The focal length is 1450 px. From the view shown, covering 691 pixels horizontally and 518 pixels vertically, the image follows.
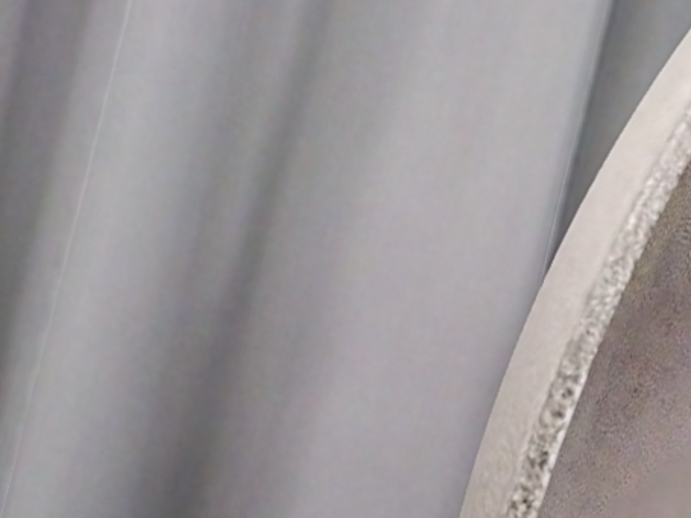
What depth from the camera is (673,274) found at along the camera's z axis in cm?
13.4

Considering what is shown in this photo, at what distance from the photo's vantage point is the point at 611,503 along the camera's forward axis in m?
0.137

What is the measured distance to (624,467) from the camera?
0.137 m

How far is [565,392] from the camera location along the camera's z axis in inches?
3.85

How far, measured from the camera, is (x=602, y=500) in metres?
0.136

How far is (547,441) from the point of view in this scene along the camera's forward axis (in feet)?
0.321

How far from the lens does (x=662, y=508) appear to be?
0.141 m

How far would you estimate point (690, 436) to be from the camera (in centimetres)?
14.1
